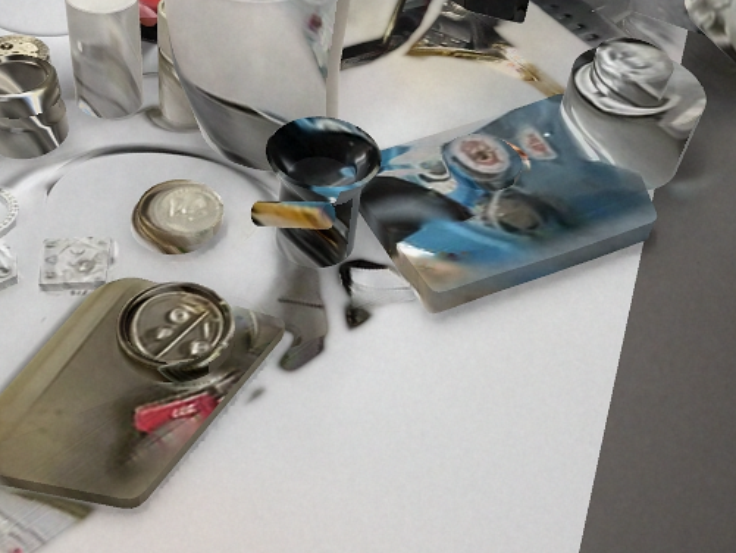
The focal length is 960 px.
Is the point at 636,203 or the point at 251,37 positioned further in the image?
the point at 636,203

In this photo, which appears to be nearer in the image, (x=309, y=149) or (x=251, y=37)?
(x=251, y=37)

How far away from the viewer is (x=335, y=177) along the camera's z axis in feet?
1.046

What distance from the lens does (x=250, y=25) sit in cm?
29.8

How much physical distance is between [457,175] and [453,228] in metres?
0.027

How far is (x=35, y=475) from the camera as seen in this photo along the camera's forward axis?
0.844 feet

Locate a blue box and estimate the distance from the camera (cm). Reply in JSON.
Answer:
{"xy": [469, 186], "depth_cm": 35.2}

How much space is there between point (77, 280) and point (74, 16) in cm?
9.9

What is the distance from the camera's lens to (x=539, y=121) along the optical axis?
38.4 centimetres

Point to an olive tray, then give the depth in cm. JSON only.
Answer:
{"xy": [105, 380], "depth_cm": 28.0}

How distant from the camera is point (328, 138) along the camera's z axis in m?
0.323

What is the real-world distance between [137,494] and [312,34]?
0.151 meters

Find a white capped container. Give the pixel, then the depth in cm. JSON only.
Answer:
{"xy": [106, 37], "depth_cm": 34.3}

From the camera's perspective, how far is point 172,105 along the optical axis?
14.45 inches

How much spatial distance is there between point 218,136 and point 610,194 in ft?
0.482

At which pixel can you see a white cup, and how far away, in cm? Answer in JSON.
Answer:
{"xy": [269, 8], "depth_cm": 29.2}

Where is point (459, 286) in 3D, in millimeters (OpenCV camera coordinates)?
(30, 3, 315)

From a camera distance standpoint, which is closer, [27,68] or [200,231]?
[200,231]

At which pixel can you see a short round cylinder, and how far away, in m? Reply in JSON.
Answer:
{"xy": [165, 219], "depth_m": 0.322}

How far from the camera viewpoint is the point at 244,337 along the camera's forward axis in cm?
29.7

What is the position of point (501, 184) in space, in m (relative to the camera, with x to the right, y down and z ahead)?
(0.049, -0.034, 0.351)

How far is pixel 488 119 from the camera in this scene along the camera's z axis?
0.381 meters
